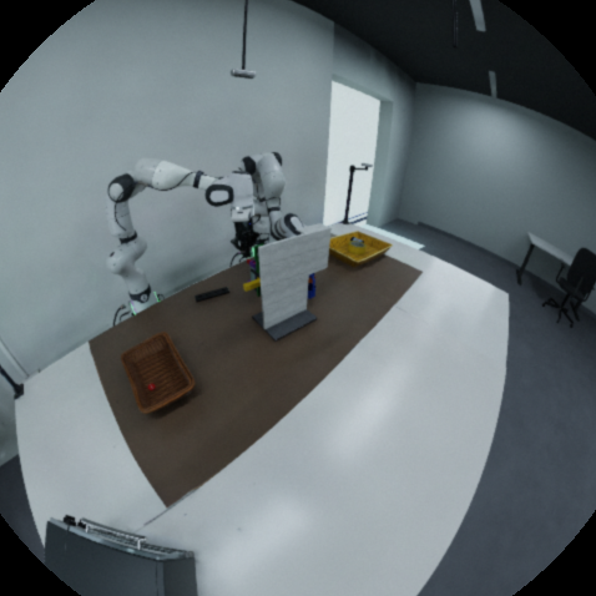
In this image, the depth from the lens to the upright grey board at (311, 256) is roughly 877 mm.
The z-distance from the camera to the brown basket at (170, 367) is 746 mm.
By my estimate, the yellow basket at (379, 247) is 1533 mm from the camera.
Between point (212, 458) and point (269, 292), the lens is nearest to point (212, 458).
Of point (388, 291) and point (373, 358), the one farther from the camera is point (388, 291).
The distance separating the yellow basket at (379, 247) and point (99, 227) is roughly 1748 mm.
